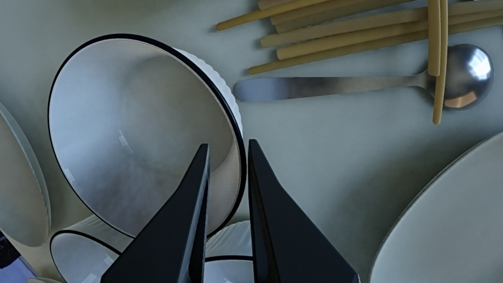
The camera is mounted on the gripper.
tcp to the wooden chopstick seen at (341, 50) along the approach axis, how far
1.7 in.
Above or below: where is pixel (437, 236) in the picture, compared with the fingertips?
Below.
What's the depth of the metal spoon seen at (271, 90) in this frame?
6.4 in.
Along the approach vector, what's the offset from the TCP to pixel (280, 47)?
2.1 in.
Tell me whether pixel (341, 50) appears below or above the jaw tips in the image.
Above.
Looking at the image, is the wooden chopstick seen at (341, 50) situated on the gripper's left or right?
Right.
